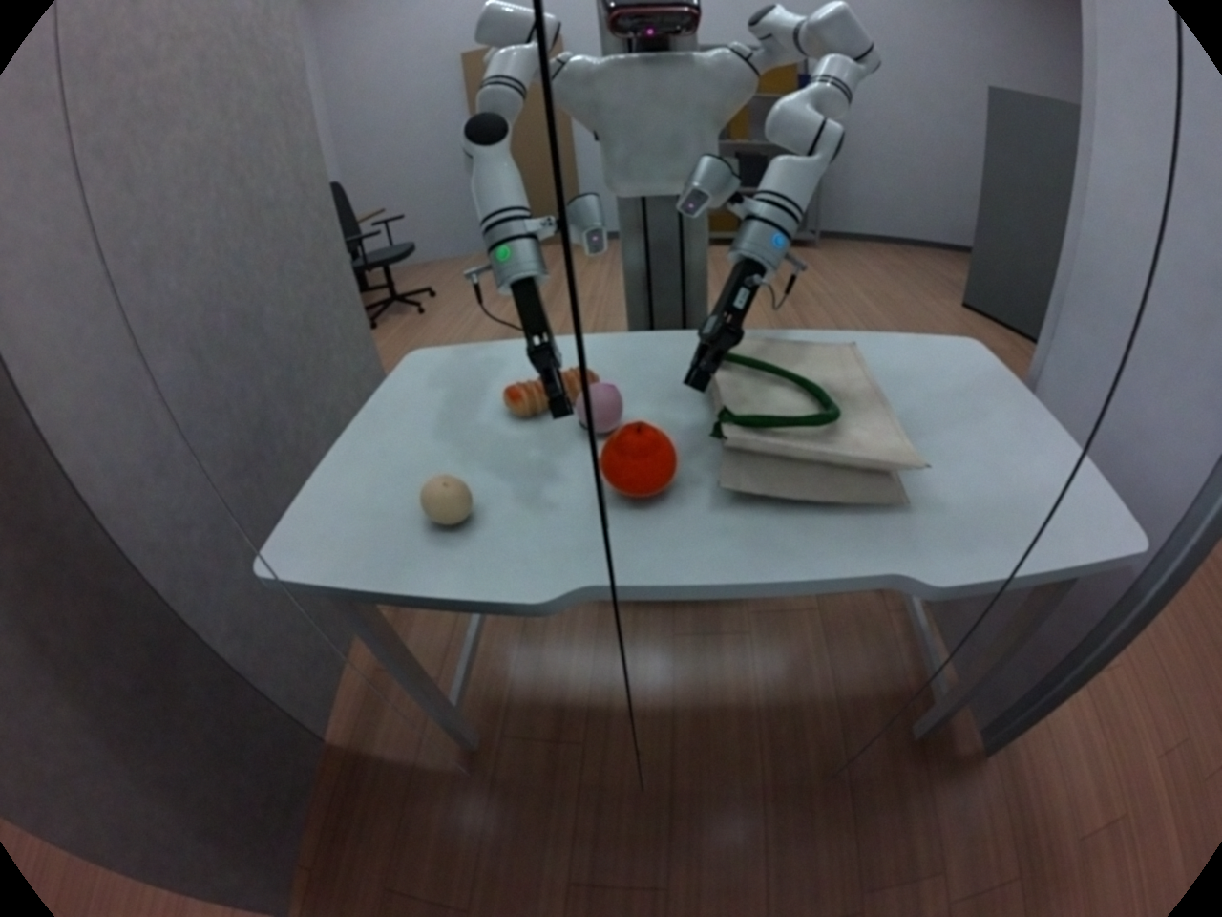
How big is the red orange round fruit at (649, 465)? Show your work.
Physical span ≈ 8.3 cm
Edges: (605, 443), (673, 477)
Span in pixels = √((673 - 605)² + (477 - 443)²) = 76 px
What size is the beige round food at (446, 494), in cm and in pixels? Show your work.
Physical span ≈ 5.6 cm
Edges: (446, 473), (446, 524)
Span in pixels = 524 - 473 = 51 px
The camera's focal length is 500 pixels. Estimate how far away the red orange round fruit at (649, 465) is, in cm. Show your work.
Depth = focal length × physical span / span in pixels = 500 × 8.3 / 76 = 54.6 cm
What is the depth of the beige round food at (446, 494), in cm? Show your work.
Depth = focal length × physical span / span in pixels = 500 × 5.6 / 51 = 54.9 cm
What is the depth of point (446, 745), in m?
1.00
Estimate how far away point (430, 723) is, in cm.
105.1
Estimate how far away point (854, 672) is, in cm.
105.4
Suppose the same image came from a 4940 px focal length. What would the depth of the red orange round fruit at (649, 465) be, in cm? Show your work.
Depth = focal length × physical span / span in pixels = 4940 × 8.3 / 76 = 539.5 cm
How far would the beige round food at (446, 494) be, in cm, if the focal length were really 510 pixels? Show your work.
Depth = focal length × physical span / span in pixels = 510 × 5.6 / 51 = 56.0 cm
